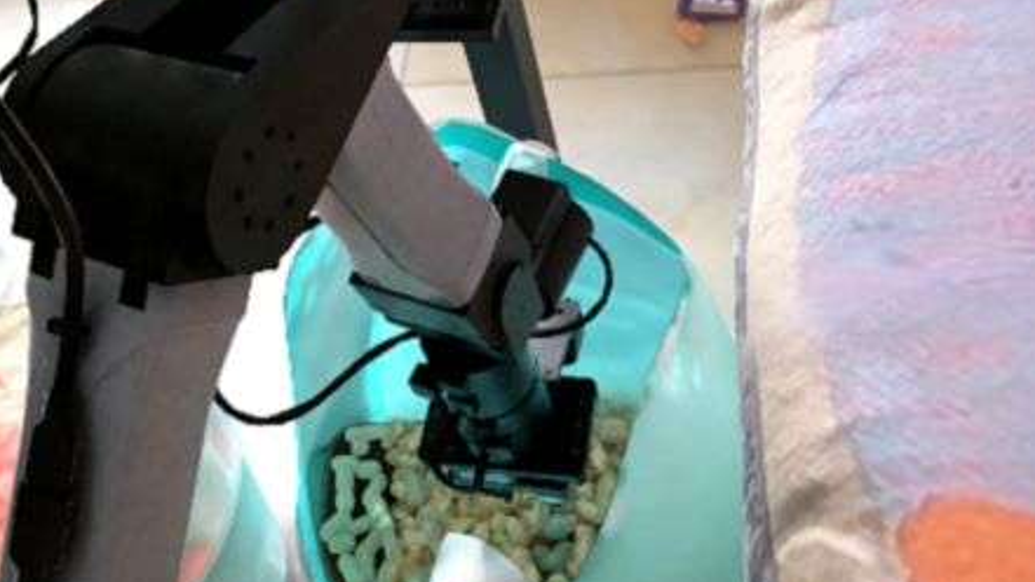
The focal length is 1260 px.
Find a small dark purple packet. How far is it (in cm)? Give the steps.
Location: (691, 1)
Edges: (673, 11), (743, 17)
Size in the image = sqrt((743 - 673)**2 + (17 - 11)**2) = 70 px
True size ~ 7.0 cm
Distance from the camera = focal length * true size / size in the image = 1260 * 7.0 / 70 = 126.0 cm
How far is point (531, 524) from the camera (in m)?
0.93
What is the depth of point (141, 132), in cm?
39.1
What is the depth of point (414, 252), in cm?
55.4
